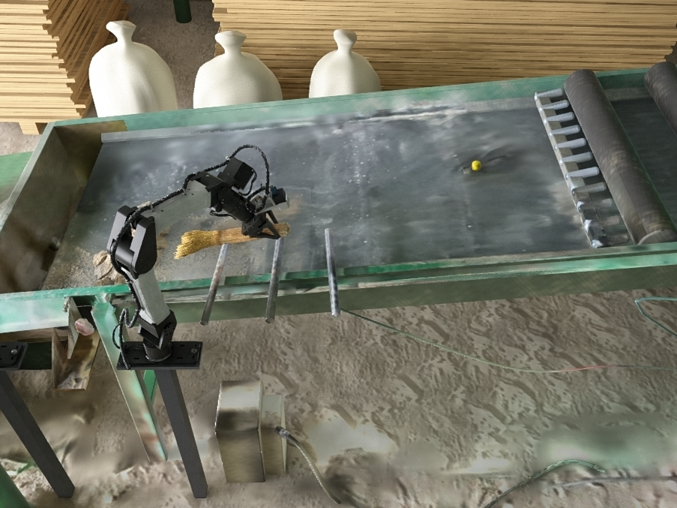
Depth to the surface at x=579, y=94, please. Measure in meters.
2.14
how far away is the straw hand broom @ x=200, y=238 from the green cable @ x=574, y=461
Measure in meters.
1.62
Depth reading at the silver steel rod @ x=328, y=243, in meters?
1.78
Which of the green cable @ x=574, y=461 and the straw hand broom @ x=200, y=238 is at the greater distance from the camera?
green cable
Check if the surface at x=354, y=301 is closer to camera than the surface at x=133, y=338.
yes
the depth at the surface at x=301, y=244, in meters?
1.93
